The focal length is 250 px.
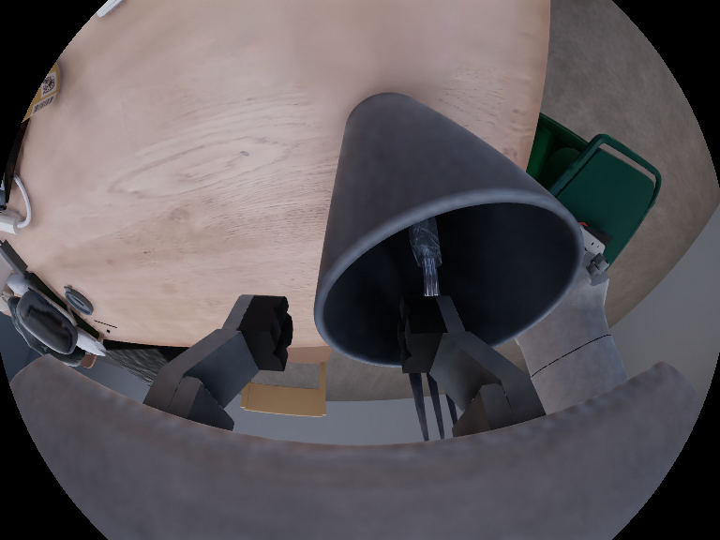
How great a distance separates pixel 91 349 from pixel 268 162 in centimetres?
81.7

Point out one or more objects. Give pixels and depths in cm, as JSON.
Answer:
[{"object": "grey disc", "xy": [81, 299], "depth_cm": 30.6}]

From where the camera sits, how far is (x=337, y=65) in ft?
0.441

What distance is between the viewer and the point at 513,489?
21 mm

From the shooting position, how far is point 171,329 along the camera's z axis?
16.11 inches

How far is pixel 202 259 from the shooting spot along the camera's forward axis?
268 mm

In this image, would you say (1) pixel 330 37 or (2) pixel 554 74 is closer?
(1) pixel 330 37

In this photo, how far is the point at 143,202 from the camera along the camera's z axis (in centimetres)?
19.7

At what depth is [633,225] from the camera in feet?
0.859

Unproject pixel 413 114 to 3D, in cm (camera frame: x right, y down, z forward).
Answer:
(2.1, -6.1, 8.6)

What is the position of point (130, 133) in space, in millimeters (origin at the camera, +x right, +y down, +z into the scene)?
(-207, -123, 139)

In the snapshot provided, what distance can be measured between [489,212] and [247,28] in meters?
0.194

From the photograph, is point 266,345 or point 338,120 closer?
point 266,345

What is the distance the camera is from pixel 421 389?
9.0cm

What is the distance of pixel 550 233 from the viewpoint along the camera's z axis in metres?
0.068

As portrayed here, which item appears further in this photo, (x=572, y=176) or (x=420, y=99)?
(x=572, y=176)

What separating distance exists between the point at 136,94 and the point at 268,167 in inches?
5.76

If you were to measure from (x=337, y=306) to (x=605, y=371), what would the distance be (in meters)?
0.255
